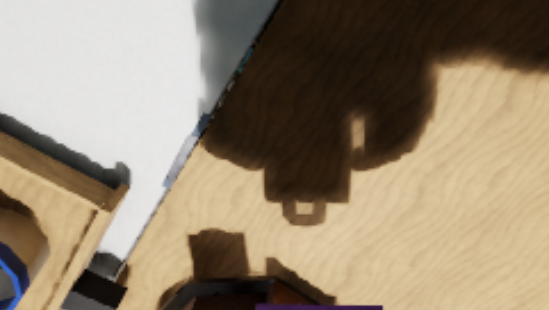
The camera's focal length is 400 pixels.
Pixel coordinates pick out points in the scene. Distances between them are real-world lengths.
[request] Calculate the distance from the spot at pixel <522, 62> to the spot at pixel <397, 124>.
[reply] 6.0 centimetres
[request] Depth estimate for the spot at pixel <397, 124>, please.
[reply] 18.5 centimetres
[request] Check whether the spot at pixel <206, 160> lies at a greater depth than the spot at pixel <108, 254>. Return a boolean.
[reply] False
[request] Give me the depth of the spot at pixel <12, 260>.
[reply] 19.3 centimetres
